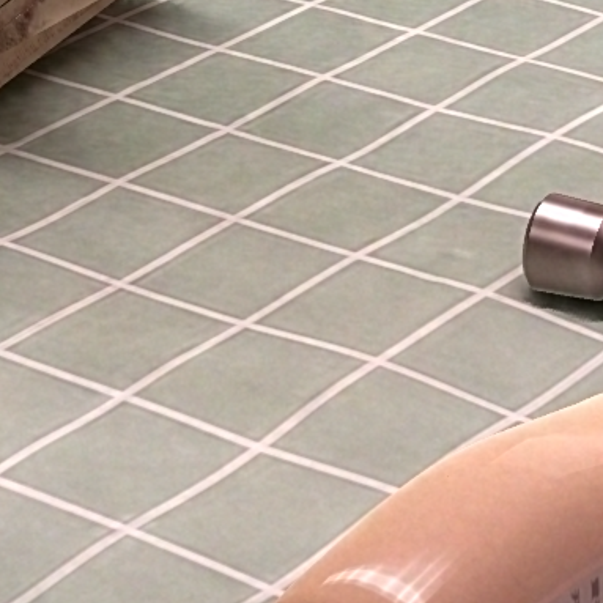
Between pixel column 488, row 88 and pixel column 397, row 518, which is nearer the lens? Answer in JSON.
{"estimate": "pixel column 397, row 518"}

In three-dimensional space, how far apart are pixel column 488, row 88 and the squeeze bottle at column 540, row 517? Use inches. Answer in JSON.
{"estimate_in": 14.2}

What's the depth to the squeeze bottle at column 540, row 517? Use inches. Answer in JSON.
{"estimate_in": 20.0}

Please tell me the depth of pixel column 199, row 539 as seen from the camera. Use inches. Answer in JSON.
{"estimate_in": 24.8}

